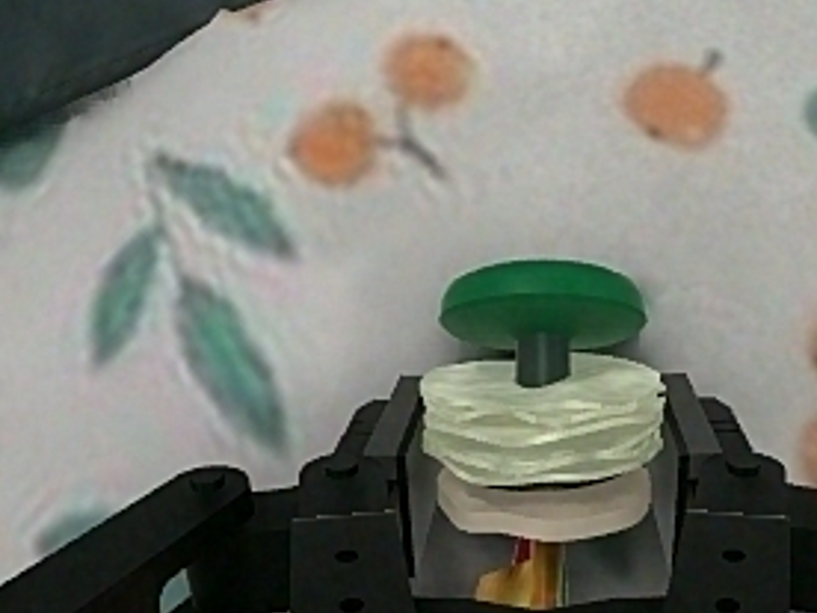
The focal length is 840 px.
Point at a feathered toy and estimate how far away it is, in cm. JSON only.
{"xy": [534, 424], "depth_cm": 12.7}
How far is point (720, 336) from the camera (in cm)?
17.0
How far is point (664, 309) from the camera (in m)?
0.172
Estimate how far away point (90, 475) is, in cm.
16.2
